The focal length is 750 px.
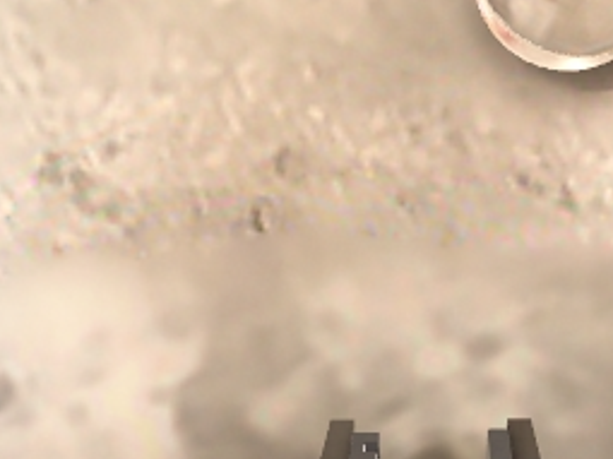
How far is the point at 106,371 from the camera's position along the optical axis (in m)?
0.279

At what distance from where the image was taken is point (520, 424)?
107 mm

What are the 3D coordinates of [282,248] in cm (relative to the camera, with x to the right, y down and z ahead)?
(-0.7, 0.6, 25.9)

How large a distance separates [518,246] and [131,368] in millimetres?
141

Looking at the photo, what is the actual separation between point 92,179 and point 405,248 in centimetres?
10.9

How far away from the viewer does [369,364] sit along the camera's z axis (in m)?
0.257

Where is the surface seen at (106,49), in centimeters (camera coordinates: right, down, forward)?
(-6.4, -6.0, 26.5)

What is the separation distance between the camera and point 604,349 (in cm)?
23.8

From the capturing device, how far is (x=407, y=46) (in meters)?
0.242

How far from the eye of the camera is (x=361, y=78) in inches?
9.71

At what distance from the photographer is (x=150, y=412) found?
0.277 meters

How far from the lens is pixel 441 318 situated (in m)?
0.250

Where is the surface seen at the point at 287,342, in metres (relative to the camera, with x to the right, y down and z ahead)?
(-0.005, 0.039, 0.263)

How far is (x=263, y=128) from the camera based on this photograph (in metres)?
0.256
